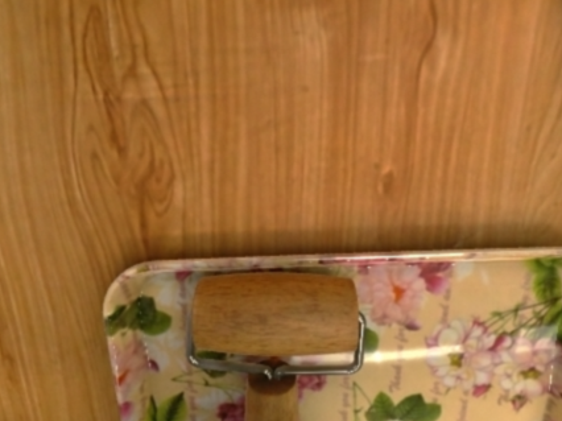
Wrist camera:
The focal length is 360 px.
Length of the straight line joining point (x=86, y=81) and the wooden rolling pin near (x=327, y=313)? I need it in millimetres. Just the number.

129

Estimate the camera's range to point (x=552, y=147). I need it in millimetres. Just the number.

152

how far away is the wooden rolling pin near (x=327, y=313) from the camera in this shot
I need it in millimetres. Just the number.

125

